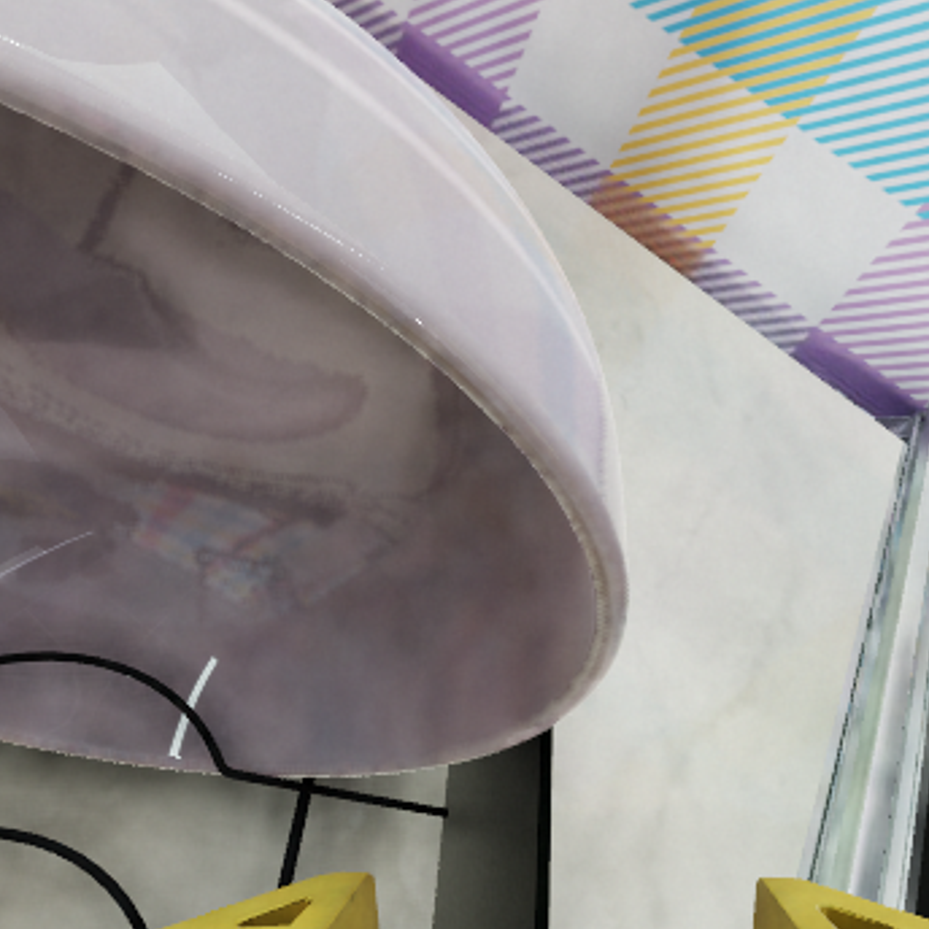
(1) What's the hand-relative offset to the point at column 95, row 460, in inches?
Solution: left: 4.0 in, up: 1.2 in, forward: 3.4 in
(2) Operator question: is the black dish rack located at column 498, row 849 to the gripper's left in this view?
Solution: yes
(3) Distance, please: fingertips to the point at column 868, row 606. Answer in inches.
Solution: 12.1 in
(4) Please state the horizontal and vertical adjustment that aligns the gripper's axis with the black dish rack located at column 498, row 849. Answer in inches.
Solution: left: 0.5 in, down: 1.2 in
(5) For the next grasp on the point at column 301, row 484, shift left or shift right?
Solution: left
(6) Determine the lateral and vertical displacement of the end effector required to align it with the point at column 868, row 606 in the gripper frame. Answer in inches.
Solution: right: 5.6 in, down: 3.2 in
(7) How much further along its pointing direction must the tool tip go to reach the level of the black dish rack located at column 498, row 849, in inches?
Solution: 1.8 in
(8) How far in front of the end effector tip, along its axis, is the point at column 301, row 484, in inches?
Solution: 3.7 in
